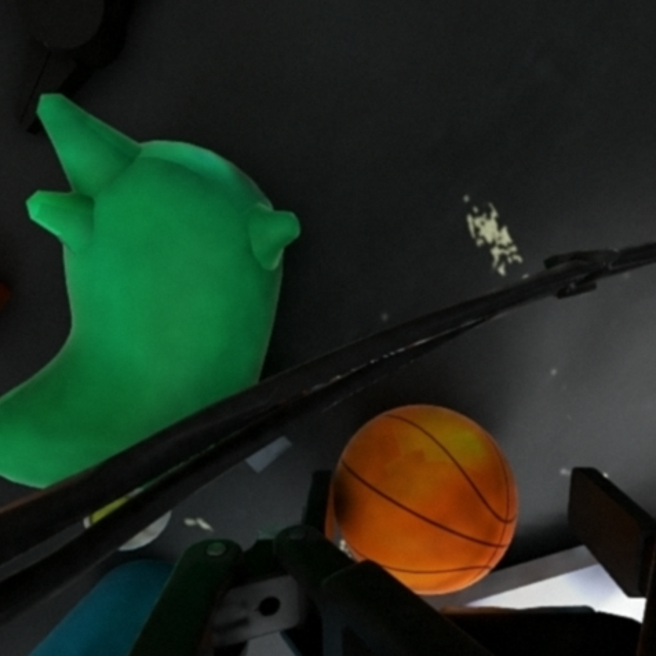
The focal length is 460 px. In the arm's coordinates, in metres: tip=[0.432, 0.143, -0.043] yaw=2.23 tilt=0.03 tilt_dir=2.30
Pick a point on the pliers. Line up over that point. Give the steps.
Pliers: at (61, 7)
Going straight down, the gripper lands at: (431, 454)
Error right in the picture ≈ -0.122 m
Error up in the picture ≈ 0.160 m
Picture right, in the arm's axes = (cos(yaw), sin(yaw)) = (cos(2.23), sin(2.23)) = (-0.612, 0.790)
Picture up, in the arm's axes = (-sin(yaw), cos(yaw)) = (-0.790, -0.612)
Move = error right × picture right + error up × picture up = -0.122 × (-0.612, 0.790) + 0.160 × (-0.790, -0.612) = (-0.052, -0.194) m
Target = tip + move = (0.432, 0.143) + (-0.052, -0.194) = (0.380, -0.051) m
Length of the move = √((-0.052)² + (-0.194)²) = 0.201 m
Lined up before the move (within 0.02 m)? 0.201 ≥ 0.02, so no
